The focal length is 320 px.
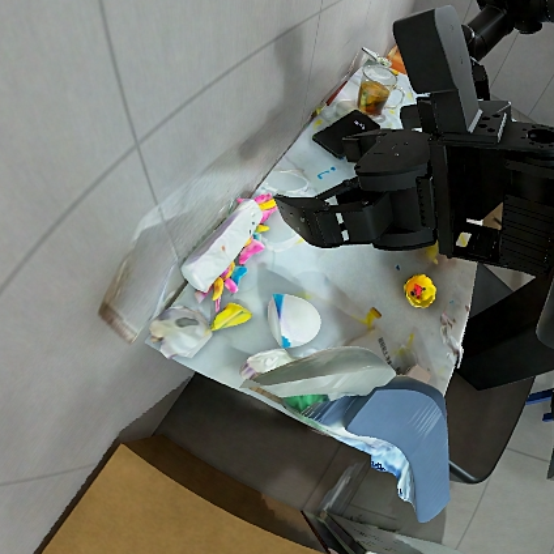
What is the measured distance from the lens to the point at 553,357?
0.455 meters

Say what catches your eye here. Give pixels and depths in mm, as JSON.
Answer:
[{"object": "white-edged grey panel", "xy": [352, 540], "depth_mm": 534}, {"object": "white elongated block", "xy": [220, 247], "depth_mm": 443}, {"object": "carton", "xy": [177, 535], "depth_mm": 464}]

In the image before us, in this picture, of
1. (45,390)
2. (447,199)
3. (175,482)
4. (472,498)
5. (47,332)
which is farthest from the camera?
(472,498)

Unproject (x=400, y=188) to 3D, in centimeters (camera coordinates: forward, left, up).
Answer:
(20.4, -8.5, 5.8)

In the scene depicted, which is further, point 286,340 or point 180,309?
point 180,309

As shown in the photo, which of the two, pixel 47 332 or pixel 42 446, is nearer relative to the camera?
pixel 47 332

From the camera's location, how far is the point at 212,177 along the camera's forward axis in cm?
39.0

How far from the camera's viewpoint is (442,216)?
205 mm

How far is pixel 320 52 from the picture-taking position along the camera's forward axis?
49.4cm

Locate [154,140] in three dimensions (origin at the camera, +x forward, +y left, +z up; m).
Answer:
(0.249, 0.107, 0.116)

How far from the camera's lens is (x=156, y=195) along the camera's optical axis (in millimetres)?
298

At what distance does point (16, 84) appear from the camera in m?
0.107

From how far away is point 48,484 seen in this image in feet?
1.174

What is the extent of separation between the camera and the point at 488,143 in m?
0.144

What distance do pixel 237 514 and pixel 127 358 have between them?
14.79 inches

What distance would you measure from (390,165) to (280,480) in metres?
0.910

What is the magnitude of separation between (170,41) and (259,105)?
0.222 m

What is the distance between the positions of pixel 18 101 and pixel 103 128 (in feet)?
0.249
